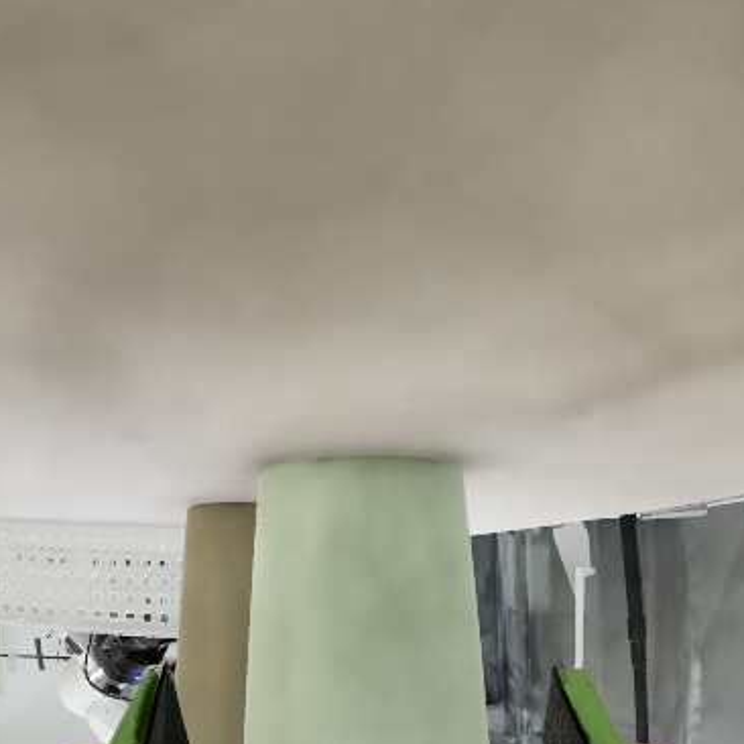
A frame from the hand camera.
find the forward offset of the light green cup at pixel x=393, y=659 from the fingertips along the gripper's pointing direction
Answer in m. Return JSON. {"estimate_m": 0.013}
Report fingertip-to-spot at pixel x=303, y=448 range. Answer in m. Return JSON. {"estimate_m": 0.063}
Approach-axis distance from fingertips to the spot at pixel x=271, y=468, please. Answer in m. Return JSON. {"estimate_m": 0.052}
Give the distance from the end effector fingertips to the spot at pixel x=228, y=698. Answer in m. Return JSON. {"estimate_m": 0.143}
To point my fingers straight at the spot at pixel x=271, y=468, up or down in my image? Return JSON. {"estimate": "up"}
